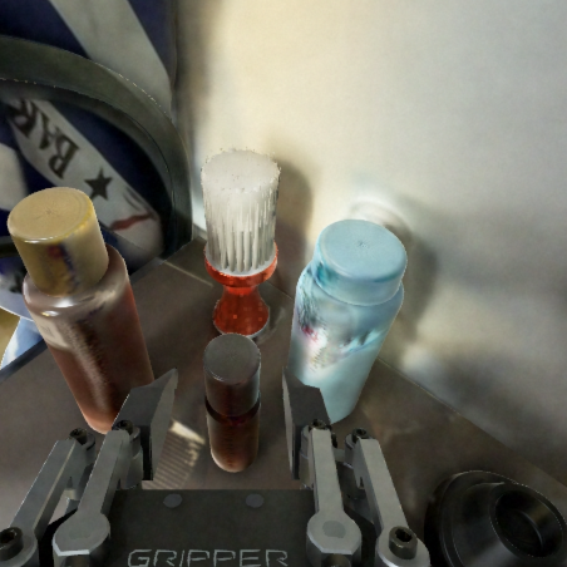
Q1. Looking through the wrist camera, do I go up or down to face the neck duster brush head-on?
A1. Up, in the camera frame.

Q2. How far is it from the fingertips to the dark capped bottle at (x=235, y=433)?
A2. Estimated at 0.062 m.

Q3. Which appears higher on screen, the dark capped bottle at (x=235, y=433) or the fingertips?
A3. In the picture, the fingertips appear higher than the dark capped bottle at (x=235, y=433).

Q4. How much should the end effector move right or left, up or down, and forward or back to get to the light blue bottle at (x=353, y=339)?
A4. Estimate: 0.064 m right, 0.004 m up and 0.027 m forward.

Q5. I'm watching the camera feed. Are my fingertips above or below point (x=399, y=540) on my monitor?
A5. In the image, the fingertips are above point (x=399, y=540).

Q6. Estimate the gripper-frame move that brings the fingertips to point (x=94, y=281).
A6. 0.068 m left, 0.037 m up and 0.022 m forward in the hand's frame.

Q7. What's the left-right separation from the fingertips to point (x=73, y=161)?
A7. Something like 0.115 m left.

